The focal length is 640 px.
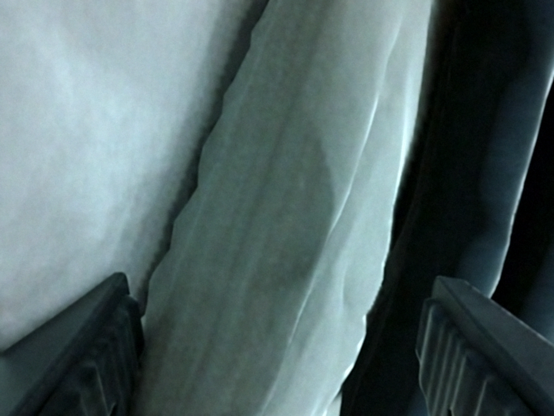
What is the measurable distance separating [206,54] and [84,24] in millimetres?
35

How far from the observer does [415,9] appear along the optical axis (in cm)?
11.8

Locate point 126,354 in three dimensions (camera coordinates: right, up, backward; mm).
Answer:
(-18, -17, -75)

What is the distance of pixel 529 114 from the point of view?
125 mm

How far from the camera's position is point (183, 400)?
0.075 metres

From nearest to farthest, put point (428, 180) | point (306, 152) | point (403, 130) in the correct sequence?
point (306, 152)
point (403, 130)
point (428, 180)

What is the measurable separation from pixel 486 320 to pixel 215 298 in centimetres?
3.2

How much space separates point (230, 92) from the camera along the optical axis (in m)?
0.100

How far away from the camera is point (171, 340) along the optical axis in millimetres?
78

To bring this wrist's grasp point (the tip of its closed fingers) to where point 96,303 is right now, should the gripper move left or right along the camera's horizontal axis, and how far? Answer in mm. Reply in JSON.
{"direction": "left", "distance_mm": 20}

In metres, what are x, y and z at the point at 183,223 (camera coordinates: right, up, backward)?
(-0.014, -0.002, -0.093)

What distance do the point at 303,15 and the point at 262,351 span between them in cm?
4.6

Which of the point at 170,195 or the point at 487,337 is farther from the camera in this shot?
the point at 170,195

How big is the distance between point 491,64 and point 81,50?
9.0 cm

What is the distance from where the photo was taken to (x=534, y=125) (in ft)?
0.420

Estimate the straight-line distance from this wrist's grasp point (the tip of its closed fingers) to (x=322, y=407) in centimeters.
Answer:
5.0

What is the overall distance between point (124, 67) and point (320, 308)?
0.157 feet

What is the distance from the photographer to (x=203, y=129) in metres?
0.100

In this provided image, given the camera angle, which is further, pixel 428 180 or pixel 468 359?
pixel 428 180

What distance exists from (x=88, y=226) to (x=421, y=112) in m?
0.092

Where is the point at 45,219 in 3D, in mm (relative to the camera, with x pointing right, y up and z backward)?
(-22, -1, -60)

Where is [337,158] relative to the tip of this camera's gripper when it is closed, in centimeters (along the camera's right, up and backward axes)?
(0.8, 2.0, -0.3)

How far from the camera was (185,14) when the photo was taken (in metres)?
0.084

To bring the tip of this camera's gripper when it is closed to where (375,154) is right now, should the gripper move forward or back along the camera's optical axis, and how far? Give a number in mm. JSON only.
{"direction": "forward", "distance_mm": 22}

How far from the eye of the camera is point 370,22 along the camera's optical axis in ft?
0.314

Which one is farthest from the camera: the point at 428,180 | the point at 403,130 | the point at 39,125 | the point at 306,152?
the point at 428,180

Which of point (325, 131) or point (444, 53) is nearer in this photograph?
point (325, 131)
